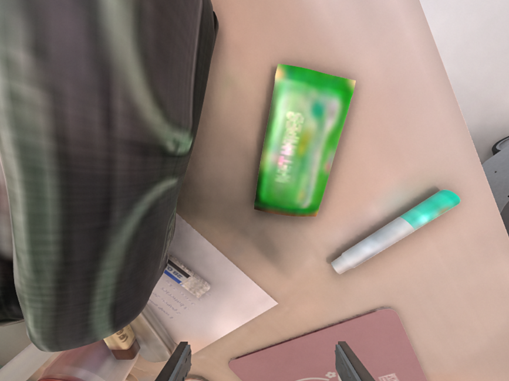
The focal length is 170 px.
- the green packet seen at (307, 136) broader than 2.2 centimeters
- Yes.
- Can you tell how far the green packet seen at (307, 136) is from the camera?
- Approximately 4.5 inches.
